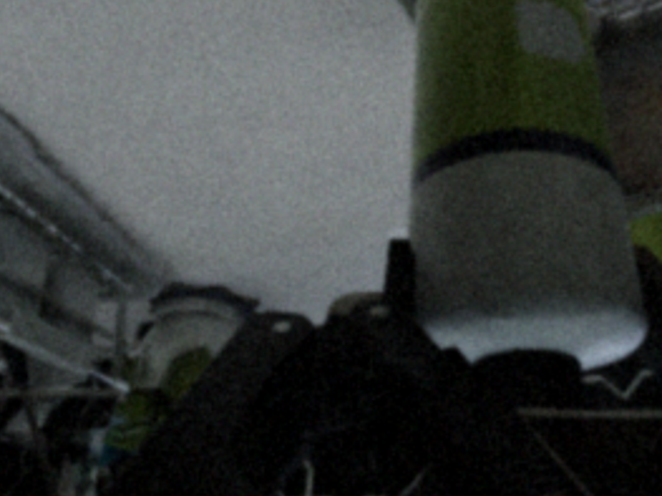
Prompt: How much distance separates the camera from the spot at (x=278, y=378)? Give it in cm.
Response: 11.0 cm

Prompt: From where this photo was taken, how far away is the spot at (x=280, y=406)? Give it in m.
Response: 0.120 m

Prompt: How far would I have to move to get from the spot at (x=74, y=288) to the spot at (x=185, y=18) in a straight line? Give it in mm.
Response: 331 mm

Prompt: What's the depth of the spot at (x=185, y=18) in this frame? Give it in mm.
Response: 365 mm

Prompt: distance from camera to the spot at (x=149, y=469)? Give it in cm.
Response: 8.9 cm

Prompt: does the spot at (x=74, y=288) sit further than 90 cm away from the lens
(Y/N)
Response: N

